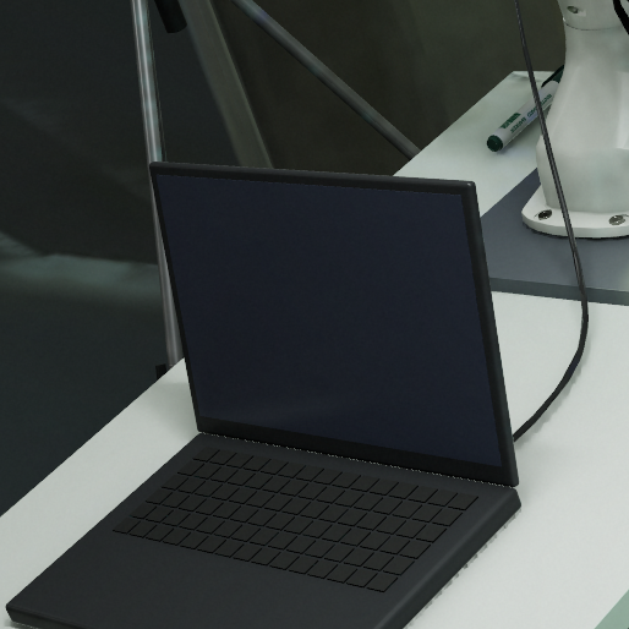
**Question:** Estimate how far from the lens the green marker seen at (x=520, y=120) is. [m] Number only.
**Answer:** 2.29

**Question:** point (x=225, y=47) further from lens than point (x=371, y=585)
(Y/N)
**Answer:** Y

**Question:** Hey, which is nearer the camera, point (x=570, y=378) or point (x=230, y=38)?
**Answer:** point (x=570, y=378)

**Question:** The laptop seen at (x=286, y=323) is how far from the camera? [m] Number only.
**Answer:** 1.85

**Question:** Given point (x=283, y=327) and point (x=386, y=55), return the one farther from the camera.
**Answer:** point (x=386, y=55)

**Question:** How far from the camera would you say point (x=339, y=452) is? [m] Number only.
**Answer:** 1.85

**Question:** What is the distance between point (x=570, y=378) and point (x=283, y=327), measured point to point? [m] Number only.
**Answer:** 0.22

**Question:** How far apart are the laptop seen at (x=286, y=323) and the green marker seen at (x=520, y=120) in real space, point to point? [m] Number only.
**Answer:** 0.53

